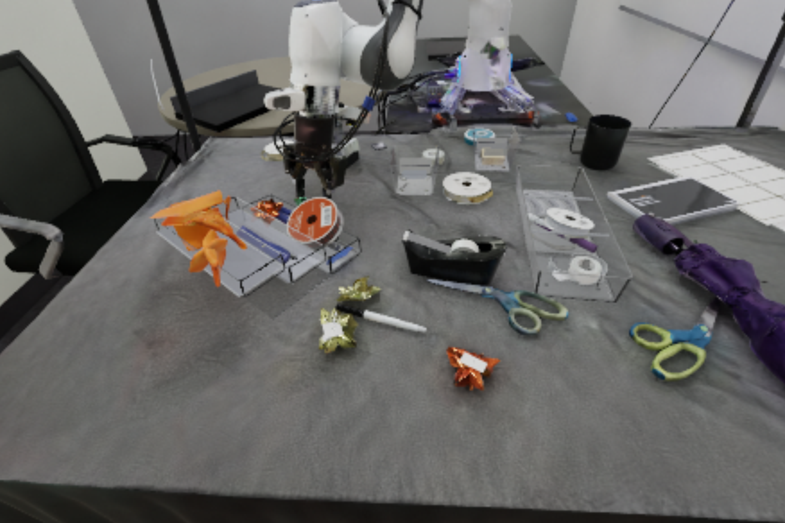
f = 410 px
### how wide is the clear container at x=409, y=174, more than 6cm?
Options: Yes | No
Yes

### Find the distance between the black tape dispenser at x=470, y=273 and the camera.
Options: 63.0cm | 34.0cm
63.0cm

### hey which is further back, the clear container at x=409, y=174 or the chair at x=18, y=172
Options: the chair | the clear container
the chair

### How far is it from the chair at x=18, y=172 over to the black tape dispenser at x=470, y=273?
Options: 143.7cm | 22.7cm | 42.0cm | 77.7cm
143.7cm

